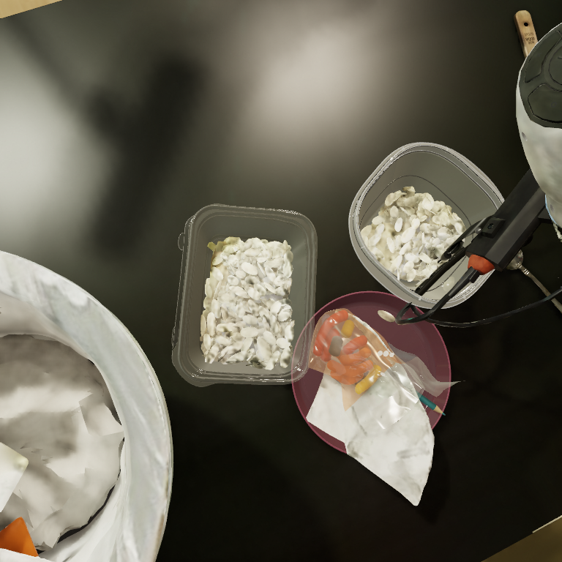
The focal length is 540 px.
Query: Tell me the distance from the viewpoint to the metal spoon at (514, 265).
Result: It's roughly 672 mm from the lens.
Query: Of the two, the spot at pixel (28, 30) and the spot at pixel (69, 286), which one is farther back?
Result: The spot at pixel (28, 30) is deeper.
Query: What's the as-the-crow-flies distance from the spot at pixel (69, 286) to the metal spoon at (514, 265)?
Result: I'd say 540 mm.
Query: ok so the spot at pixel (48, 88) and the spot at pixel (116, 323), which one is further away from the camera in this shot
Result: The spot at pixel (48, 88) is further away.
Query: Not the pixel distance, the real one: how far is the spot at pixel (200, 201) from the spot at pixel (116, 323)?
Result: Looks like 326 mm.
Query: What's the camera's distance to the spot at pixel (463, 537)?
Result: 622 mm, roughly.
